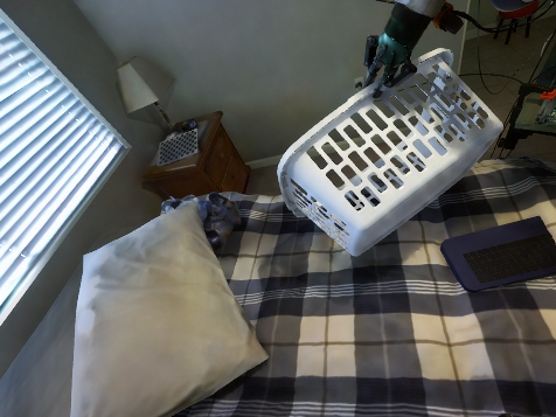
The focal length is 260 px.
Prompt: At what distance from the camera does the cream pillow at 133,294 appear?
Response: 83.1 centimetres.

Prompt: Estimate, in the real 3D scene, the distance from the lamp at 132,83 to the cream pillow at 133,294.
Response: 147.7 centimetres.

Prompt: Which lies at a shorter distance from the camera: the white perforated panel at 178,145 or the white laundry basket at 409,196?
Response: The white laundry basket.

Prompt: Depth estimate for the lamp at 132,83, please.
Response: 176.6 centimetres.

